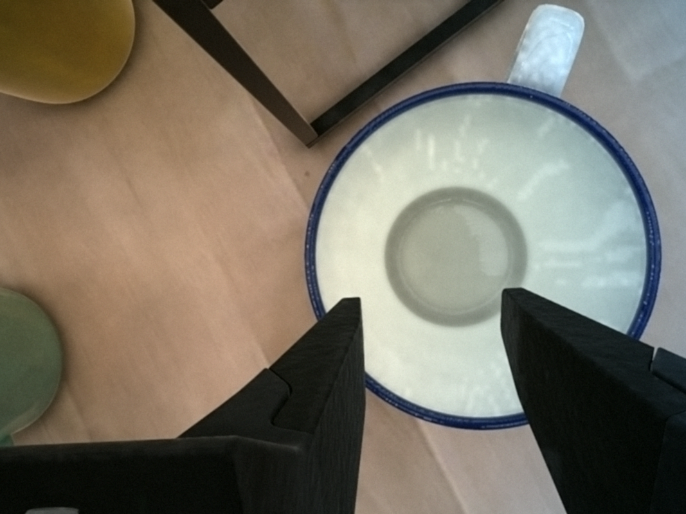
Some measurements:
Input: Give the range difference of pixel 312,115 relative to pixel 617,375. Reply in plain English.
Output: Just about 7 inches.
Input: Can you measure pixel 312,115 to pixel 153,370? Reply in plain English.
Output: About 5 inches, straight-line.
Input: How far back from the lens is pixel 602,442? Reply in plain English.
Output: 3 inches, roughly.
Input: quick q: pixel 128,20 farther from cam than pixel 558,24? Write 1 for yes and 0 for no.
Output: 1
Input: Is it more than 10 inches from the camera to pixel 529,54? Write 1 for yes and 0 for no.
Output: 0
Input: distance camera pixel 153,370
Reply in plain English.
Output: Maybe 10 inches.
